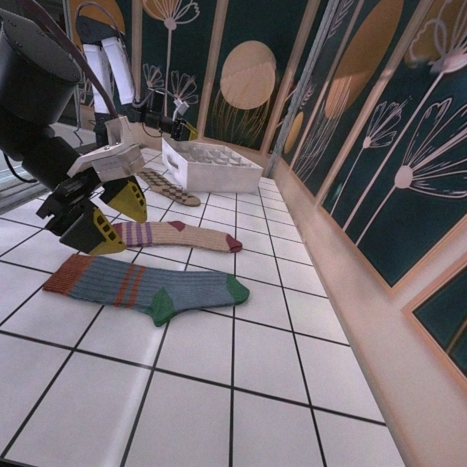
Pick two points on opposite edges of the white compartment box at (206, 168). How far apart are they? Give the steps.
True size ≈ 41.0 cm
Endpoints: (163, 163), (261, 176)
Size in the image = √((261 − 163)² + (176 − 163)²) = 99 px
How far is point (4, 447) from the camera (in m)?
0.182
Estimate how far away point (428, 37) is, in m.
0.348
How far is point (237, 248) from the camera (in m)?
0.496
